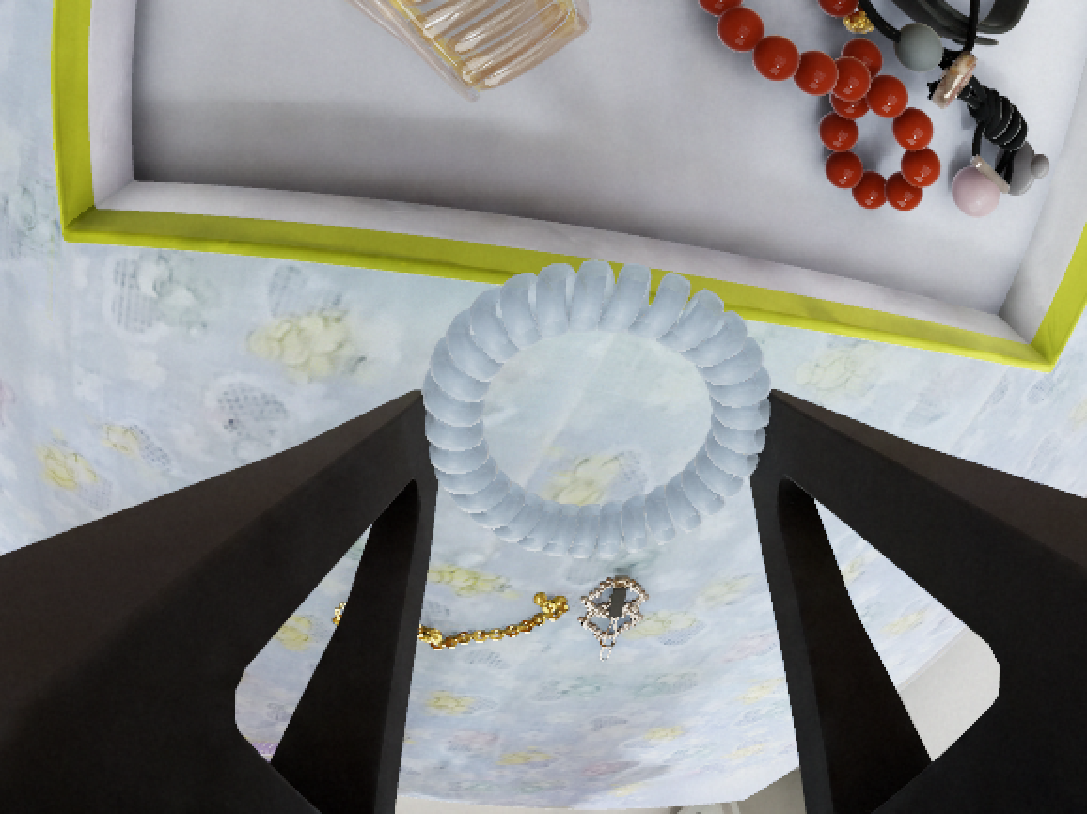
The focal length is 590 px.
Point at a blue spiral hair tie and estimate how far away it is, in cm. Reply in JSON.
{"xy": [732, 382], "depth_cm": 7.7}
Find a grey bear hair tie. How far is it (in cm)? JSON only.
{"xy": [1016, 160], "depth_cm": 13.1}
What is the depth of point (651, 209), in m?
0.145
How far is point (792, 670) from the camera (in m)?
0.069
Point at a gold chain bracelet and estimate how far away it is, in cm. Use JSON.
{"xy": [555, 604], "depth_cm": 21.9}
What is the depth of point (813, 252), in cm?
15.6
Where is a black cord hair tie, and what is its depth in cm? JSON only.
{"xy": [929, 51], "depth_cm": 10.5}
